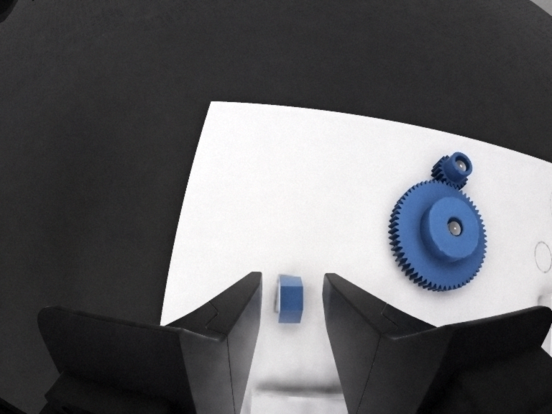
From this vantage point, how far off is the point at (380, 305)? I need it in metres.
0.071 m
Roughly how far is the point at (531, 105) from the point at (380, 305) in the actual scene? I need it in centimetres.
29.8 cm
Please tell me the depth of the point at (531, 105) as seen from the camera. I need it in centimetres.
19.8 cm
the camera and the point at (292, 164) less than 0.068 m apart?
no
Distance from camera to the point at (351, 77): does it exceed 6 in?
yes
